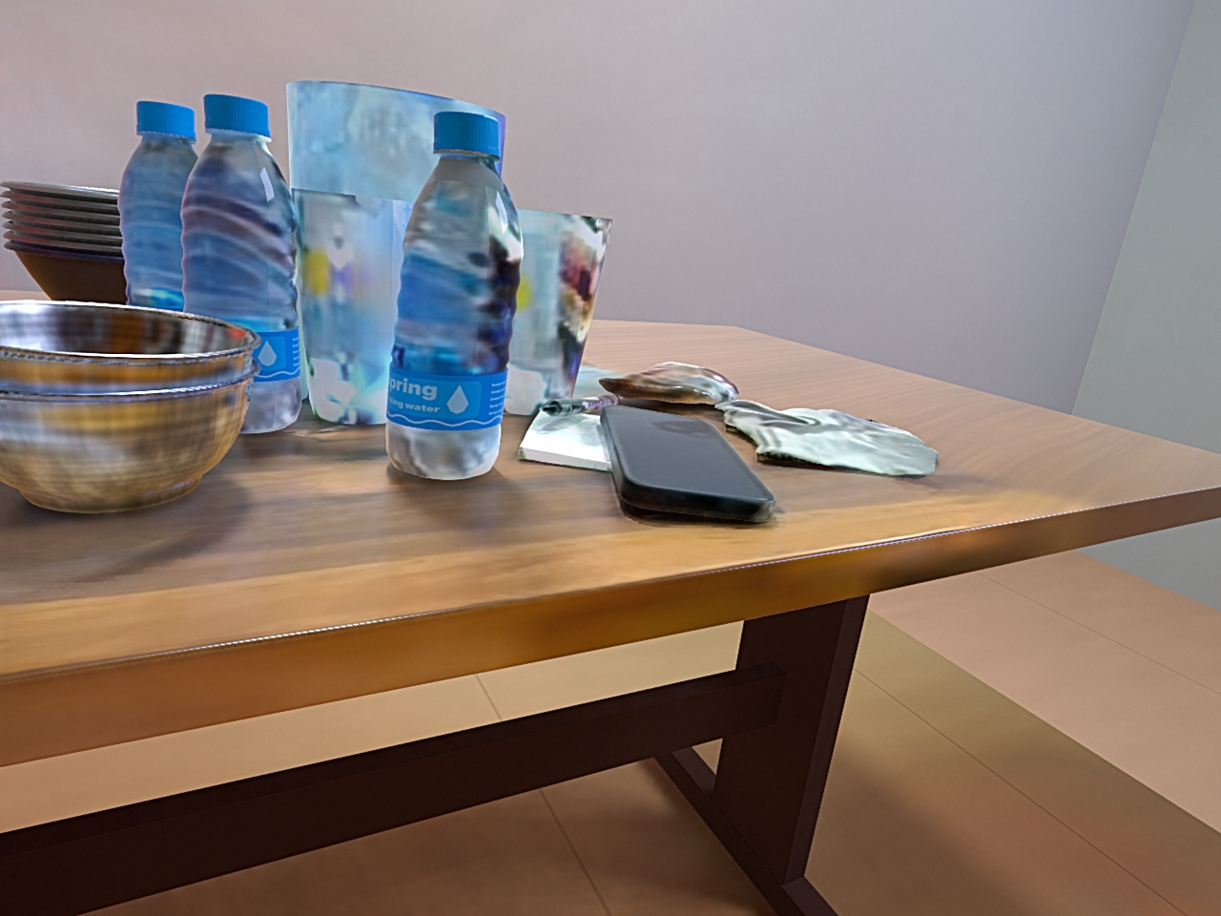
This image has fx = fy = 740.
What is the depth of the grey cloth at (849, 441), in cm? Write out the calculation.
Physical span ≈ 15.2 cm
Opposite edges: (725, 422), (938, 455)
Span in the image = sqrt((938 - 725)^2 + (455 - 422)^2) = 216 px
Depth = focal length * physical span / span in the image = 740 * 15.2 / 216 = 52.1 cm
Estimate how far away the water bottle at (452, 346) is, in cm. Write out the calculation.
Physical span ≈ 15.9 cm
Opposite edges: (438, 478), (473, 151)
Span in the image = sqrt((473 - 438)^2 + (478 - 151)^2) = 329 px
Depth = focal length * physical span / span in the image = 740 * 15.9 / 329 = 35.8 cm
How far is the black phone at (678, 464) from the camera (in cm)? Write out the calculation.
Physical span ≈ 8.5 cm
Opposite edges: (607, 453), (759, 478)
Span in the image = sqrt((759 - 607)^2 + (478 - 453)^2) = 154 px
Depth = focal length * physical span / span in the image = 740 * 8.5 / 154 = 40.8 cm
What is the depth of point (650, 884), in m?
1.043
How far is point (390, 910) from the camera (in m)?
0.961
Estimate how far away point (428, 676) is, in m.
0.260
